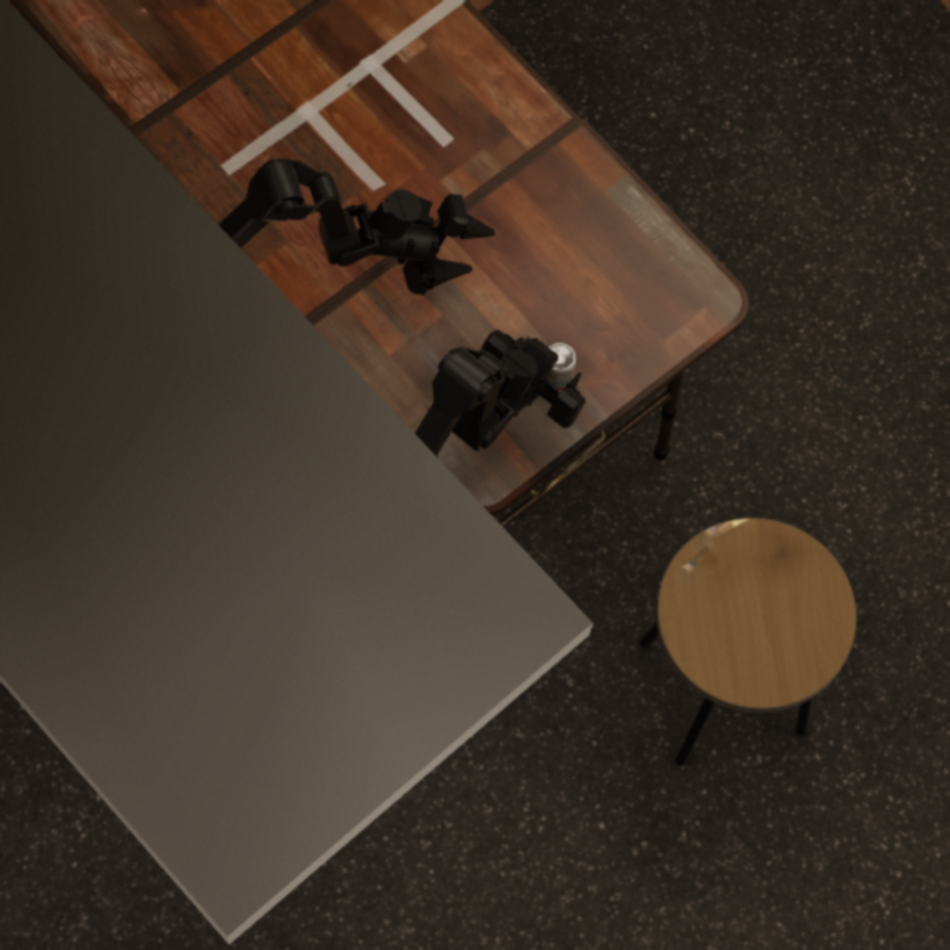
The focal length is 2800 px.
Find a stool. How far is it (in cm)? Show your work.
Location: (738, 585)
Edges: (665, 653), (856, 604)
Size in the image = sqrt((856 - 665)^2 + (653 - 604)^2) = 197 px
True size: about 33.6 cm
Distance = focal length * true size / size in the image = 2800 * 33.6 / 197 = 477.6 cm
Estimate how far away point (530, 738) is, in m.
5.071
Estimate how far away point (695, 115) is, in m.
5.531
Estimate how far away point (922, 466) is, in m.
5.291
